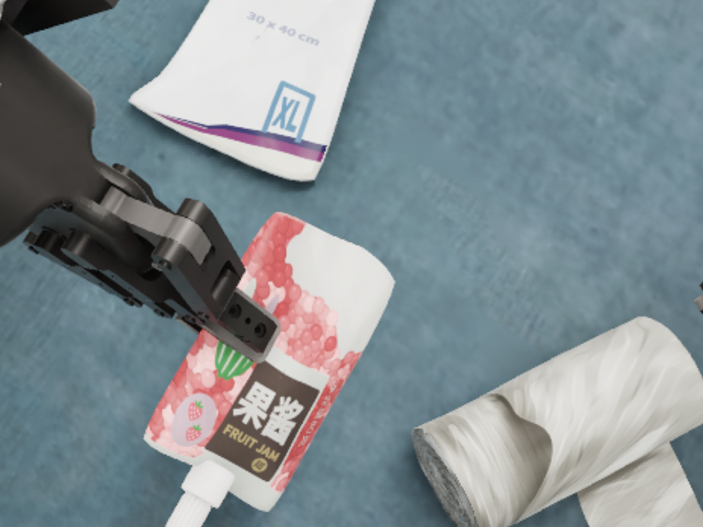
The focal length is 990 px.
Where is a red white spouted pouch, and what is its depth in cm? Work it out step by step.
Position in the image: (323, 314)
Endpoints: (194, 494), (339, 239)
Span in pixels = sqrt((339 - 194)^2 + (494 - 239)^2) = 293 px
True span: about 13.6 cm
Distance = focal length * true span / span in pixels = 990 * 13.6 / 293 = 46.0 cm
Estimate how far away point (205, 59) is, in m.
0.601
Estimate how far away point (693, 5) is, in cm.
64.1
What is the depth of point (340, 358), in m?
0.468
